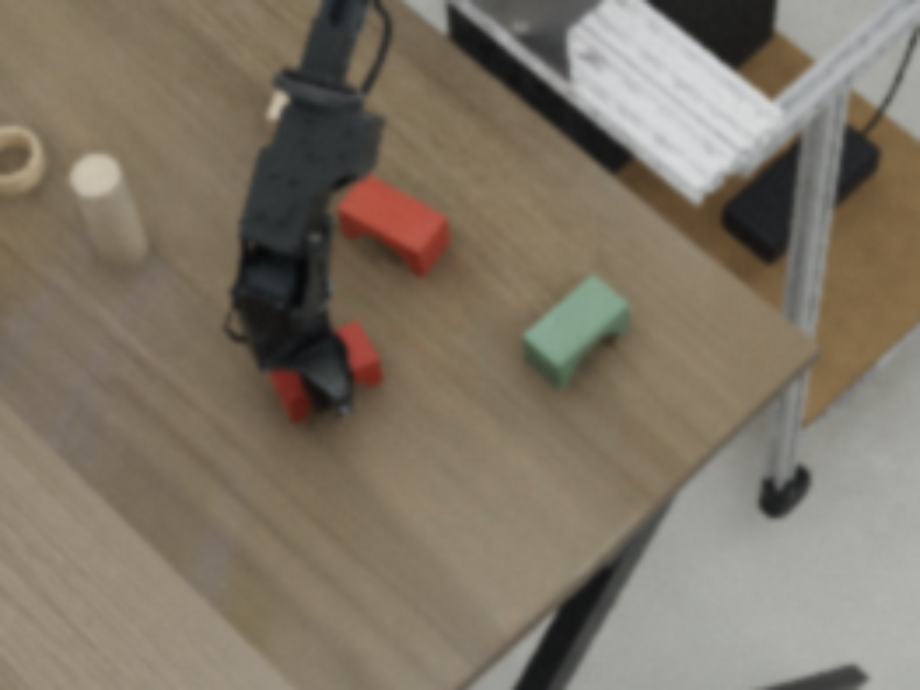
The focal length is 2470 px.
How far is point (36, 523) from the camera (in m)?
1.292
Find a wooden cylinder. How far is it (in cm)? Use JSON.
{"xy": [113, 194], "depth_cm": 144.8}
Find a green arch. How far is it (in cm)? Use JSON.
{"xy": [561, 337], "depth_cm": 144.2}
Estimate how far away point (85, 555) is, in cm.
128.1
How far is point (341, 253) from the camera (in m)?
1.516
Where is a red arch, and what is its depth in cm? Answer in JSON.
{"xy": [358, 211], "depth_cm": 149.3}
